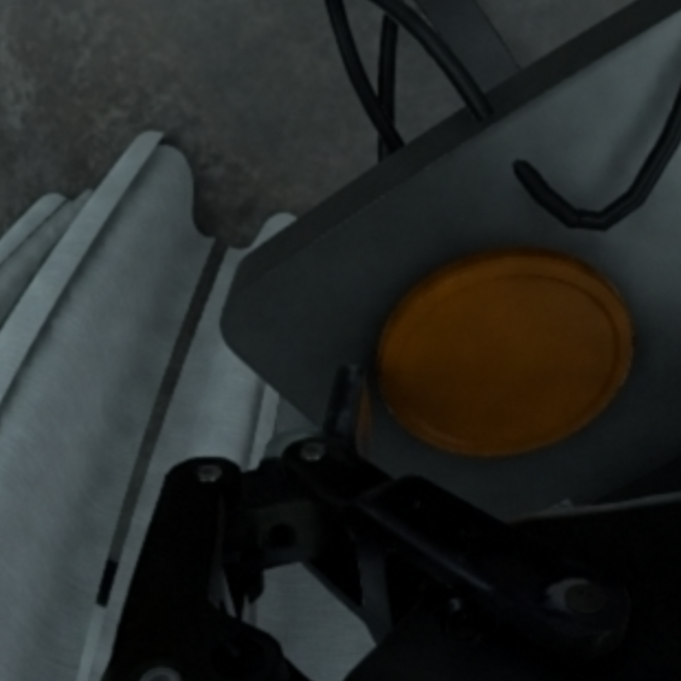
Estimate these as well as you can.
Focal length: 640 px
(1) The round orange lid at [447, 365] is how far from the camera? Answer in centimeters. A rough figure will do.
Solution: Roughly 16 centimeters.
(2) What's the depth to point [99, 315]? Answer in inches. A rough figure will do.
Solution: Roughly 27 inches.
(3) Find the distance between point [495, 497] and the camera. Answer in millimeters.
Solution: Roughly 206 millimeters.
